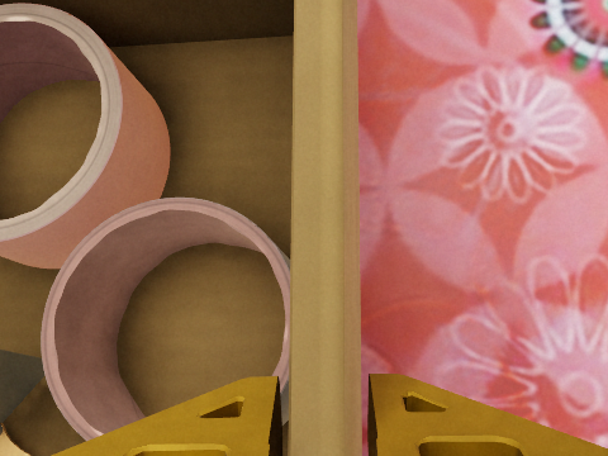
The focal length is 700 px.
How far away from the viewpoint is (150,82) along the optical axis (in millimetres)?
301

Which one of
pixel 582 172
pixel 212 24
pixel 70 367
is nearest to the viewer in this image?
pixel 70 367

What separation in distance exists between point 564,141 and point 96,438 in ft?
0.778

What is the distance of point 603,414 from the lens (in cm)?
24.6

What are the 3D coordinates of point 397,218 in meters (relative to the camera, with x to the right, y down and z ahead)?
(0.037, -0.004, 0.277)

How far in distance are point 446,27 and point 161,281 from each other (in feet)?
0.513

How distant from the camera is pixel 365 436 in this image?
0.260 m

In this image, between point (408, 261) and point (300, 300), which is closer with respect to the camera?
point (300, 300)

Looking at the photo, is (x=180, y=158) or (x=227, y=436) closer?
(x=227, y=436)

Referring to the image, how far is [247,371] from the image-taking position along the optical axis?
0.265 m

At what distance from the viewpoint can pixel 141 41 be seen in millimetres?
302

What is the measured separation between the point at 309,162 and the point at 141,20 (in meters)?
0.230

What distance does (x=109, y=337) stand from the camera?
0.269 m

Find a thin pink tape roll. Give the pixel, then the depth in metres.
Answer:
[77,384], 0.234 metres

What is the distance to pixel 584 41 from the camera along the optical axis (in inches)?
10.93

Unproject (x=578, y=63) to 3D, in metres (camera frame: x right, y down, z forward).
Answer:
(0.109, -0.065, 0.276)

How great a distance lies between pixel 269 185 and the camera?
28.1cm
